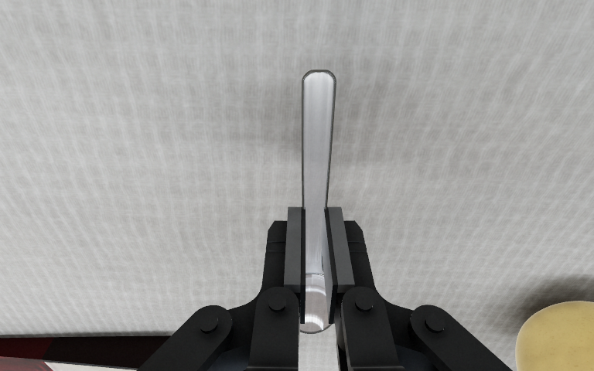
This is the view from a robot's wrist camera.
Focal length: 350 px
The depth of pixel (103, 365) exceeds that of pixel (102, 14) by 0.129 m.
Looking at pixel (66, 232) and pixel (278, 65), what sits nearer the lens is pixel (278, 65).
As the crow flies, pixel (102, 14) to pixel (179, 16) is 0.029 m.
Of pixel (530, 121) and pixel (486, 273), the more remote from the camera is pixel (486, 273).
